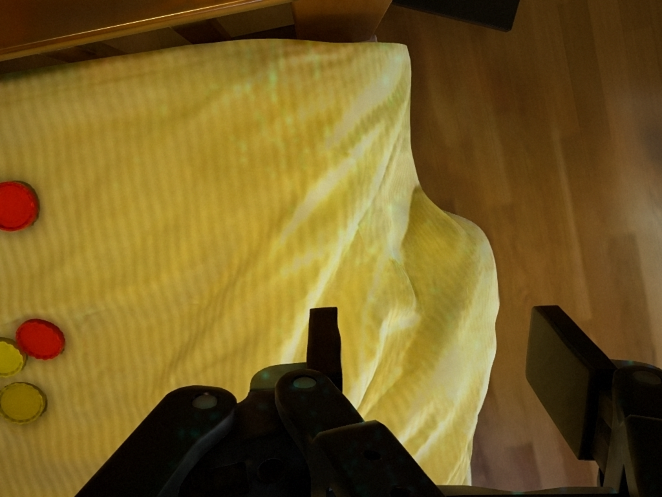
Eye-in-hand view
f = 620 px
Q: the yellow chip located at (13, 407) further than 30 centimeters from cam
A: yes
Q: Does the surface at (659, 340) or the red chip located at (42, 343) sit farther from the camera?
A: the surface at (659, 340)
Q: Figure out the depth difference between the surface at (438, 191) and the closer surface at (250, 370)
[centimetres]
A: roughly 83.6 centimeters
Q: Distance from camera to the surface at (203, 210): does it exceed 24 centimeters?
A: yes
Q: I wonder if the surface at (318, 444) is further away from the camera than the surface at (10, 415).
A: no
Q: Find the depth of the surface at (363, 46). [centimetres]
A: roughly 44.7 centimeters
